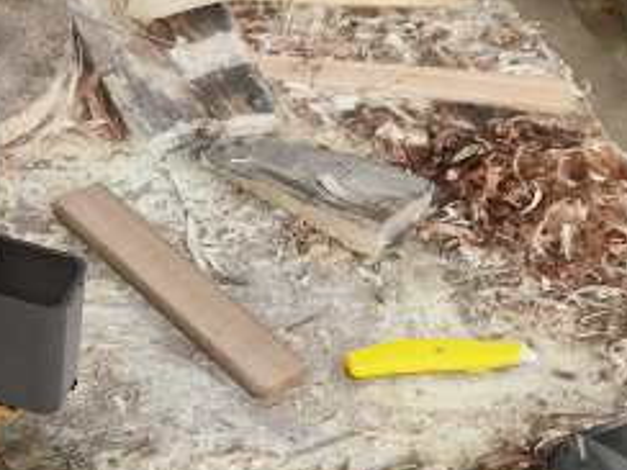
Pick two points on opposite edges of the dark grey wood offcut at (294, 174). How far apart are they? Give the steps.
Physical size ≈ 17.7 cm
Edges: (218, 144), (413, 222)
Size in pixels = √((413 − 218)² + (222 − 144)²) = 210 px
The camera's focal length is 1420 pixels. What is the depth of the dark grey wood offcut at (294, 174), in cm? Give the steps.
Depth = focal length × physical size / size in pixels = 1420 × 17.7 / 210 = 119.7 cm
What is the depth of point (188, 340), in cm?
103.3
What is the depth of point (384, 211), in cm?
113.2
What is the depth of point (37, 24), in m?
1.174
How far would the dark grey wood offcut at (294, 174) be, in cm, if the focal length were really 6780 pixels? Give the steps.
Depth = focal length × physical size / size in pixels = 6780 × 17.7 / 210 = 571.5 cm
